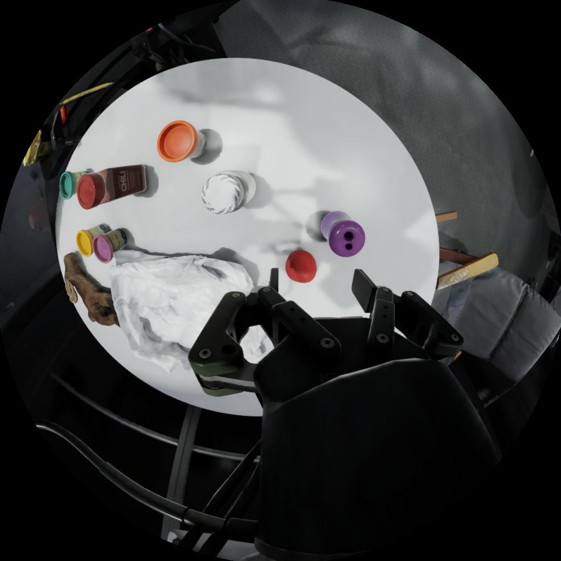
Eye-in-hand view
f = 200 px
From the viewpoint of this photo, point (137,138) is 18.4 centimeters away.
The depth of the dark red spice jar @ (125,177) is 17.3 centimeters.
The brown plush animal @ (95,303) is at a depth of 30.2 centimeters.
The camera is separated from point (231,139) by 20.2 centimeters.
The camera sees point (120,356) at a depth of 48.7 centimeters.
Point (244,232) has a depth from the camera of 27.1 centimeters.
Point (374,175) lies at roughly 22.1 centimeters from the camera.
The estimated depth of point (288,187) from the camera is 23.7 centimeters.
